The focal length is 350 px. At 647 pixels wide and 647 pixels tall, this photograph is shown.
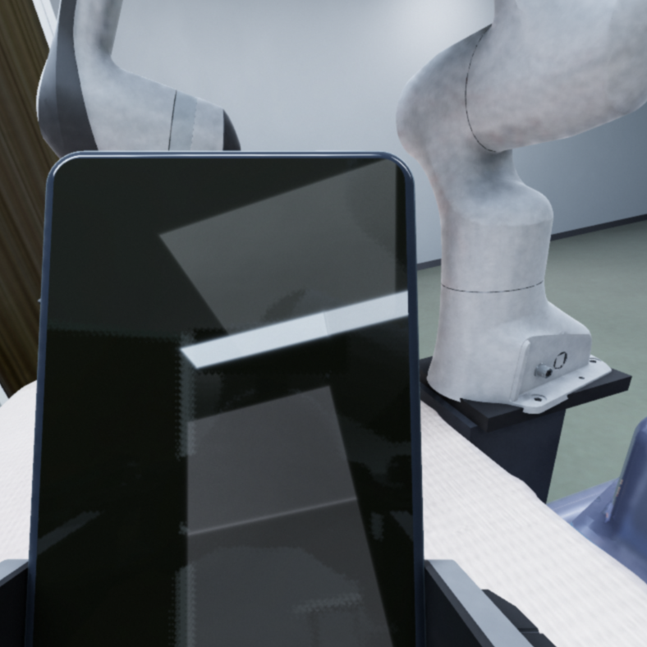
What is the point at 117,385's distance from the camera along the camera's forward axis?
61mm

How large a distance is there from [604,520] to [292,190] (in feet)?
1.875

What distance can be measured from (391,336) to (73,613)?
77mm

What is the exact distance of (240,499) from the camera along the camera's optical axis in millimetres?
59

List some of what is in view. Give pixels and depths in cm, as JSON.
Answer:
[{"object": "black phone", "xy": [231, 507], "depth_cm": 5.9}]

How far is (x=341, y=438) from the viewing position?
0.207ft

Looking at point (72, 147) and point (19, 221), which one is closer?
point (72, 147)

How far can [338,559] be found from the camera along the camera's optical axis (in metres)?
0.059

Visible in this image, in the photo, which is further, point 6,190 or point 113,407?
point 6,190

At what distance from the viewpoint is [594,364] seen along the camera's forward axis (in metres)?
0.493

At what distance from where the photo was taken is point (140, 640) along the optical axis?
0.053m

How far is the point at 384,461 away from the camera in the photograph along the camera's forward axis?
63 mm

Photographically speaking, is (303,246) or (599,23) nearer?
(303,246)

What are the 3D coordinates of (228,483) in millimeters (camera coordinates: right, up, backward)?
(-18, -30, -60)

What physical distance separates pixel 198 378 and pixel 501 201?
16.08 inches

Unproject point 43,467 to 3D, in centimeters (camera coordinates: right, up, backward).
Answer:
(-5.2, -2.7, -5.7)

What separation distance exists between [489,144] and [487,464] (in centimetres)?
32.8

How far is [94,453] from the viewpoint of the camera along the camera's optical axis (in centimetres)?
5.8
